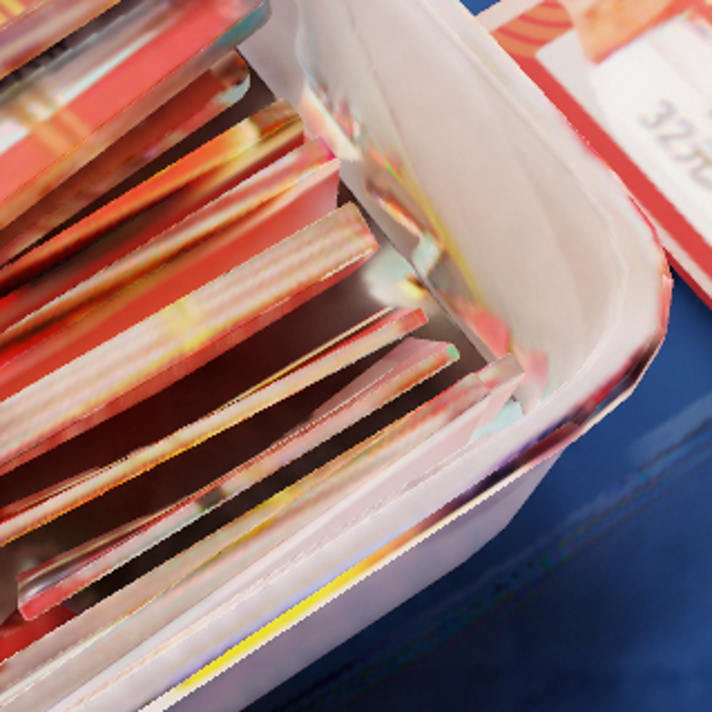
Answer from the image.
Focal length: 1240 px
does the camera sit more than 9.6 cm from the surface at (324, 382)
Yes
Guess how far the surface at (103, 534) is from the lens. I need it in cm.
20.9
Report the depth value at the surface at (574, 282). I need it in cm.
18.0
